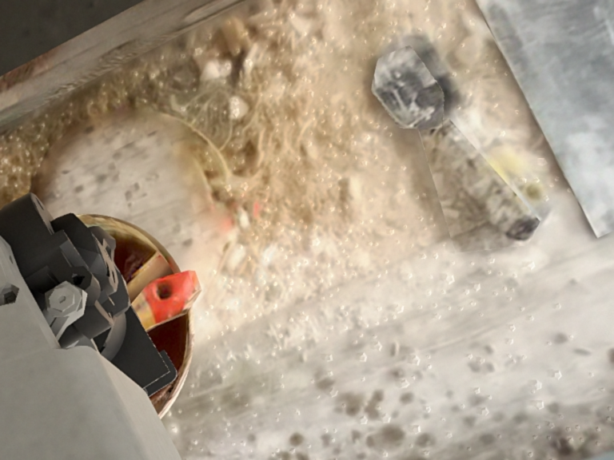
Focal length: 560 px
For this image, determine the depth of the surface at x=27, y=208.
The camera is 7.9 in from the surface at x=27, y=208.
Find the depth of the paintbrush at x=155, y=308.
Close to 17.2 in.
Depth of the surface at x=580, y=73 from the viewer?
Around 17.0 in.
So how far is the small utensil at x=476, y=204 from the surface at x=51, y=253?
roughly 13.2 in
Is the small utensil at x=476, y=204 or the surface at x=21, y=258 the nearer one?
Closer: the surface at x=21, y=258
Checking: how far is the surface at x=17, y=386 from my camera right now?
6.2 in.
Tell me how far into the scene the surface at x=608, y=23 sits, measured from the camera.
Roughly 17.0 in from the viewpoint.
